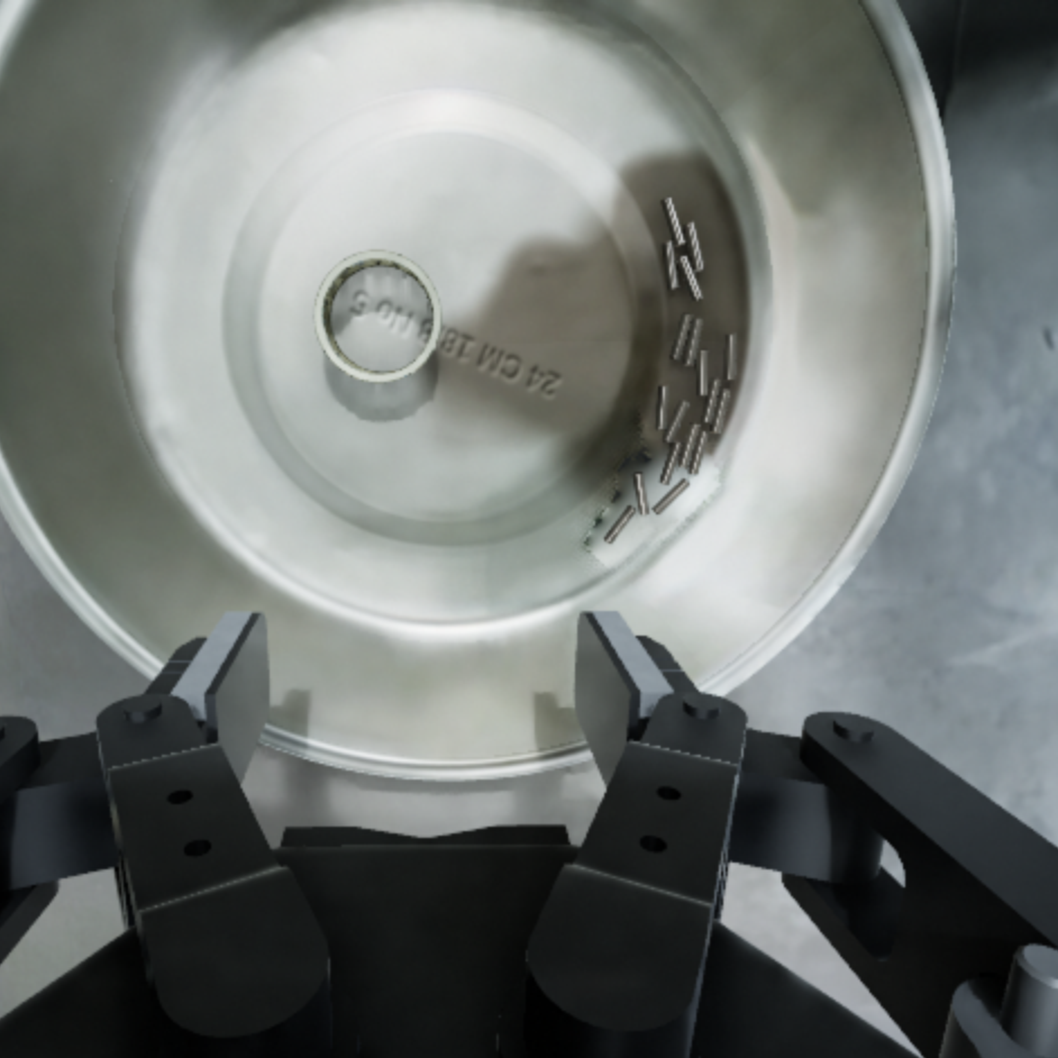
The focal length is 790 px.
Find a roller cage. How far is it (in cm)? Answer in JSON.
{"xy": [421, 358], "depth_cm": 20.9}
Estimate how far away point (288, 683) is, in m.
0.222
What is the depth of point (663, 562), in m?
0.241
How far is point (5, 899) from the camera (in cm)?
10.1
